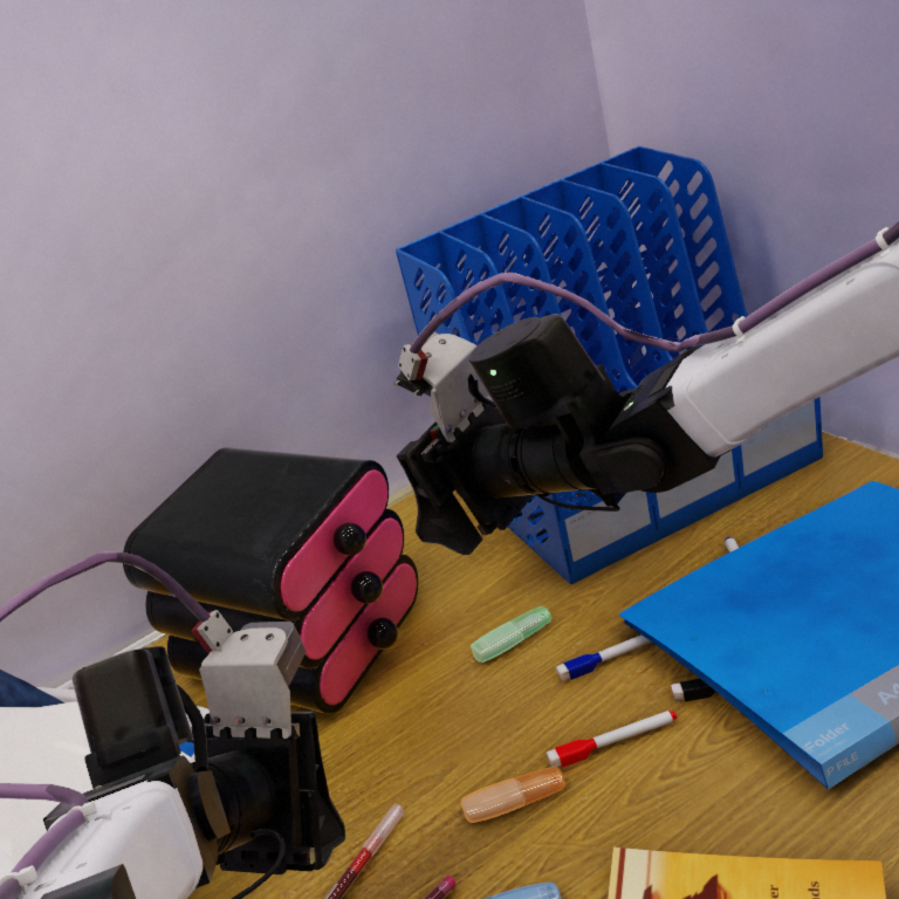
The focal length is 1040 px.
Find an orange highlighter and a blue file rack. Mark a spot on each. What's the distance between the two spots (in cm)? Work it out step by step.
Orange highlighter: pixel (488, 800), depth ~ 83.0 cm
Blue file rack: pixel (492, 233), depth ~ 112.1 cm
Gap in the image plane ~ 51.7 cm
Depth gap = 112.1 - 83.0 = 29.1 cm
Distance = sqrt(gap in the image plane**2 + depth gap**2) = sqrt(51.7**2 + 29.1**2) = 59.3 cm
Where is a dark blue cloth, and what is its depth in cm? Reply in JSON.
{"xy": [15, 690], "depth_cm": 96.3}
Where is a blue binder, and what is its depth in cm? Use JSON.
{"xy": [832, 626], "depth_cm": 86.6}
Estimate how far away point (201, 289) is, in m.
1.090
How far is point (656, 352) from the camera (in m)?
1.213
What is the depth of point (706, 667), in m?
0.858
